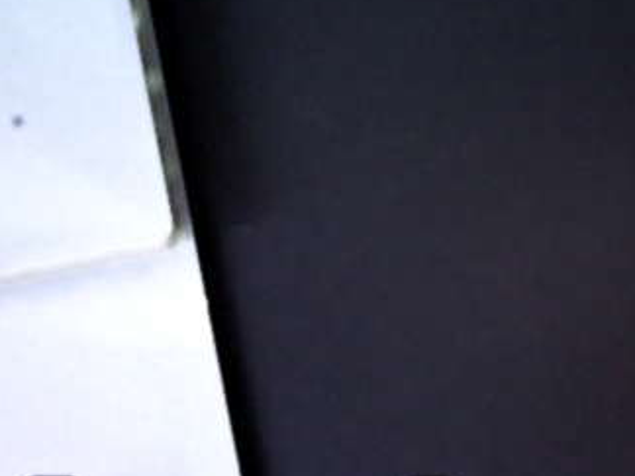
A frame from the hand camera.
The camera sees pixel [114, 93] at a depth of 20.0 centimeters.
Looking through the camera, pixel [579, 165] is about 22.3 centimeters away.
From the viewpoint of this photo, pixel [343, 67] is 22.2 centimeters away.
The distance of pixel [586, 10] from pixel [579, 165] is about 2.9 centimeters.
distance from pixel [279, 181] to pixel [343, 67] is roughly 2.4 centimeters
